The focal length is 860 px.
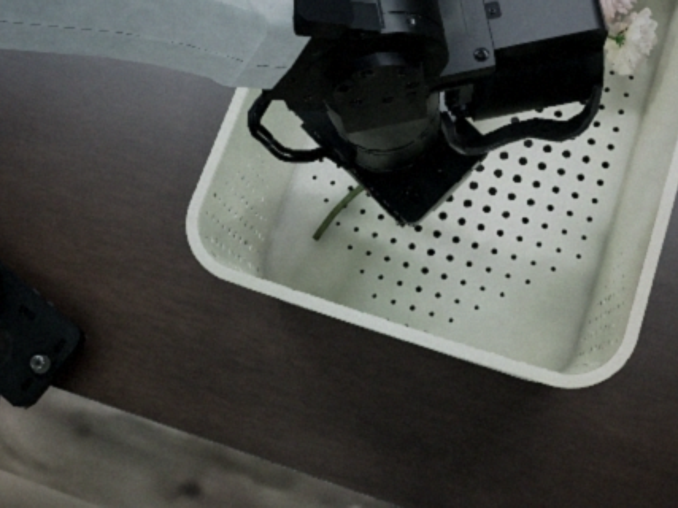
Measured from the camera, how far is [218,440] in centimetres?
60.5

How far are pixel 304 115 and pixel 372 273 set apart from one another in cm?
16.2

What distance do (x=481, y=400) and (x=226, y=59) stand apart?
1.191ft

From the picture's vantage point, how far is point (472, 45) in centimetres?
35.6

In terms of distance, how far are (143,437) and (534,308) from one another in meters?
0.934

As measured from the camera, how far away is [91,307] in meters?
0.639

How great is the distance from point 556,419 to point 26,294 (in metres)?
0.386

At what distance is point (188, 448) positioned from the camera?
4.469ft

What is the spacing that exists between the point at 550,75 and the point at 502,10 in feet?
0.126

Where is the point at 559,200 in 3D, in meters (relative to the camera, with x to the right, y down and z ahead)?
(0.158, -0.038, 0.613)

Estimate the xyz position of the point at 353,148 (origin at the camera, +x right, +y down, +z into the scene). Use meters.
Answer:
(0.007, -0.054, 0.440)

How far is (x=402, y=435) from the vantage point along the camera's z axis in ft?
1.939

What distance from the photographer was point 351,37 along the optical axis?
0.974ft

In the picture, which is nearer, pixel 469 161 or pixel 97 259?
pixel 469 161

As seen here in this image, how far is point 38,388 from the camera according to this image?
60.3 cm

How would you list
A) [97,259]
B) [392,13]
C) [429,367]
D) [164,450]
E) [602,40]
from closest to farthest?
[392,13]
[602,40]
[429,367]
[97,259]
[164,450]

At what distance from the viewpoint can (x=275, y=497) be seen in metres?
1.329

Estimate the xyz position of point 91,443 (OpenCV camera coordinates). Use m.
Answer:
(-0.398, 0.305, 1.380)

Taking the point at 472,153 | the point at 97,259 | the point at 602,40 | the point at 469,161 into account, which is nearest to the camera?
the point at 602,40

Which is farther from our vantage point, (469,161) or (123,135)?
(123,135)

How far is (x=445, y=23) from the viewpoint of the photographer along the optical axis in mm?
360

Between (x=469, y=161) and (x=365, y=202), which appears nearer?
(x=469, y=161)

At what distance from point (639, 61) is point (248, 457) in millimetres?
952
